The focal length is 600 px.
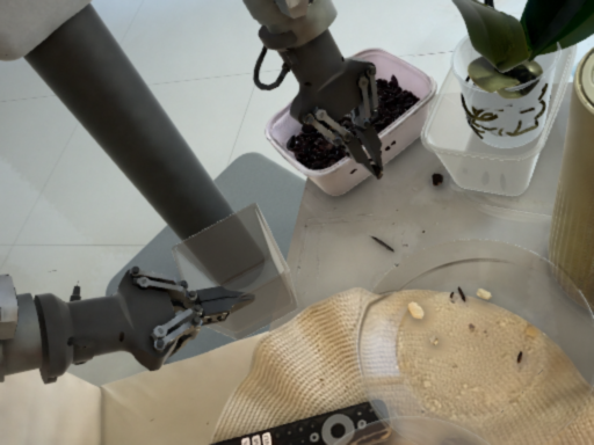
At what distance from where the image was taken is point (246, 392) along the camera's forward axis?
2.161ft

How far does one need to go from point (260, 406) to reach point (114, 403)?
0.548 meters

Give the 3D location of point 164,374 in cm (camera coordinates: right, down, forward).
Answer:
(-24.3, 27.9, 110.5)

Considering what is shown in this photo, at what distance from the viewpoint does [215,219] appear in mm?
1234

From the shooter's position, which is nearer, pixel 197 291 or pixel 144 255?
pixel 197 291

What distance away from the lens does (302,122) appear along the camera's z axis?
0.585 m

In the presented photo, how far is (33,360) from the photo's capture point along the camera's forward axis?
0.471 m

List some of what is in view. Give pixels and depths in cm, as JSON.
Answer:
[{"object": "potted orchid", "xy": [499, 49], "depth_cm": 56.7}, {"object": "clear plate", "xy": [547, 329], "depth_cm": 58.6}, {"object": "clear square container", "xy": [211, 262], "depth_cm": 67.2}]

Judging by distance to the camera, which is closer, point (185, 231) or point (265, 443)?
point (265, 443)

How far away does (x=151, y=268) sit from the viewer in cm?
154.2

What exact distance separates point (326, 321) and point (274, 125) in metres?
0.285

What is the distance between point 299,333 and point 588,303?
0.291 m

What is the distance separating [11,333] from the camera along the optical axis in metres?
0.434

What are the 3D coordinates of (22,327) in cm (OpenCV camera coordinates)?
(-21.0, 8.0, 46.2)

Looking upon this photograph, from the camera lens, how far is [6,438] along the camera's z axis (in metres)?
0.883

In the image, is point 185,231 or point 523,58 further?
point 185,231

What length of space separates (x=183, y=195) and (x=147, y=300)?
629 millimetres

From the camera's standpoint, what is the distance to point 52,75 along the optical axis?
0.905 meters
